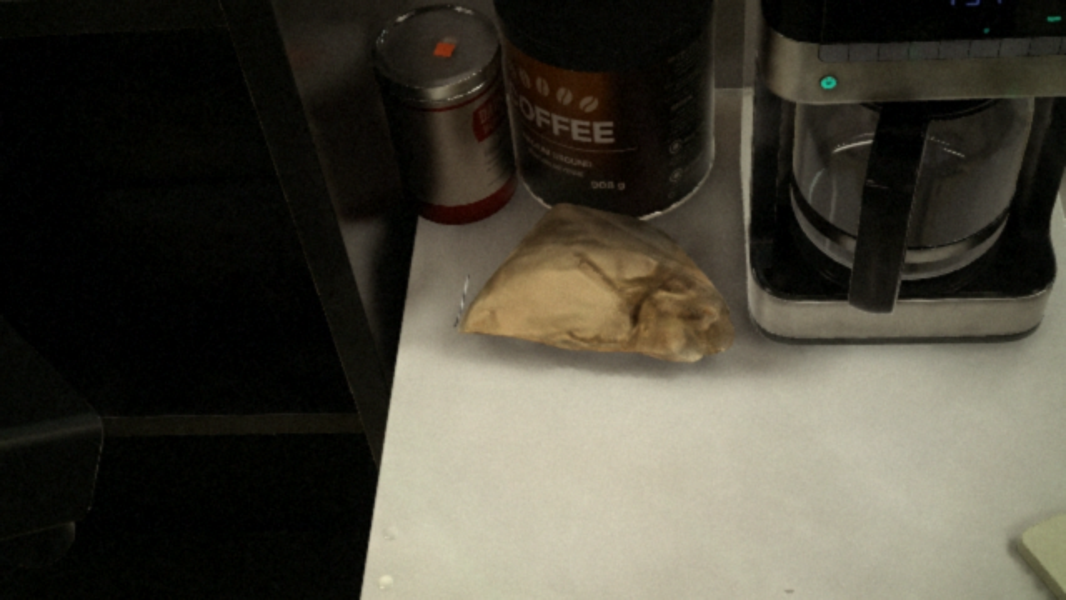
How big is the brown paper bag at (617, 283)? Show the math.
True size ≈ 15.5 cm
Edges: (500, 265), (724, 300)
Size in pixels = √((724 - 500)² + (300 - 265)²) = 227 px
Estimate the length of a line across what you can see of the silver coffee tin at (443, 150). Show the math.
True size ≈ 8.8 cm
Edges: (396, 158), (512, 139)
Size in pixels = √((512 - 396)² + (158 - 139)²) = 118 px
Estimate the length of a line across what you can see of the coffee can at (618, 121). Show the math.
True size ≈ 14.9 cm
Edges: (513, 129), (714, 114)
Size in pixels = √((714 - 513)² + (129 - 114)²) = 202 px
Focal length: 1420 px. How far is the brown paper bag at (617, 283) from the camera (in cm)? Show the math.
Distance = focal length · true size / size in pixels = 1420 · 15.5 / 227 = 97.0 cm
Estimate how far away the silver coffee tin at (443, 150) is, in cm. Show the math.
Distance = focal length · true size / size in pixels = 1420 · 8.8 / 118 = 105.9 cm
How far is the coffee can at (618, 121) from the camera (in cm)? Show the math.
Distance = focal length · true size / size in pixels = 1420 · 14.9 / 202 = 104.7 cm
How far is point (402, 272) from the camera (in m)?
1.116
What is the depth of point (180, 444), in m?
1.694
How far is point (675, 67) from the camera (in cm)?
97.3
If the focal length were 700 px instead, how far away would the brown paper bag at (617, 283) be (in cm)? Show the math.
Distance = focal length · true size / size in pixels = 700 · 15.5 / 227 = 47.8 cm
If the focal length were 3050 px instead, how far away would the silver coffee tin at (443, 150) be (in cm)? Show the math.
Distance = focal length · true size / size in pixels = 3050 · 8.8 / 118 = 227.5 cm
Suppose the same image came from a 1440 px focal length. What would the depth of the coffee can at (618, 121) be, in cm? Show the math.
Distance = focal length · true size / size in pixels = 1440 · 14.9 / 202 = 106.2 cm
